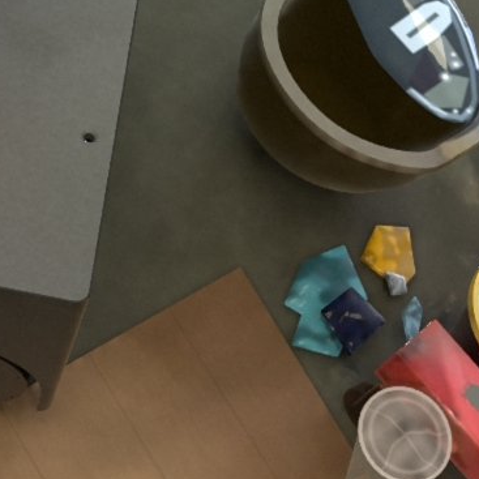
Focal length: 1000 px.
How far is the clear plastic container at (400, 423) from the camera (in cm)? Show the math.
True span ~ 9.2 cm
Opposite edges: (356, 442), (447, 462)
Apparent span = sqrt((447 - 356)**2 + (462 - 442)**2) = 93 px
Distance from the camera = focal length * true span / apparent span = 1000 * 9.2 / 93 = 98.9 cm
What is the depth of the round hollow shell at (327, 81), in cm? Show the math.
True span ~ 26.9 cm
Opposite edges: (240, 109), (472, 36)
Apparent span = sqrt((472 - 240)**2 + (109 - 36)**2) = 243 px
Distance from the camera = focal length * true span / apparent span = 1000 * 26.9 / 243 = 110.7 cm
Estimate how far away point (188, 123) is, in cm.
121.6
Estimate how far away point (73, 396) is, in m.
1.04
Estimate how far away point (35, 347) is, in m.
0.83
